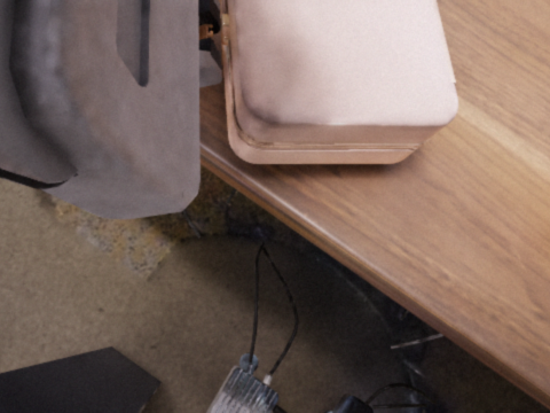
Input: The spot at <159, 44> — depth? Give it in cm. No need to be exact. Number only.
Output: 14
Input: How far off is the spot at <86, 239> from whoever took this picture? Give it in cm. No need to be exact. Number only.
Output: 106
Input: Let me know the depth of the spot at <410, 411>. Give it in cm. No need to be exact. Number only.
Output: 107
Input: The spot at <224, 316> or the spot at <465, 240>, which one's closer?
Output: spot at <465, 240>
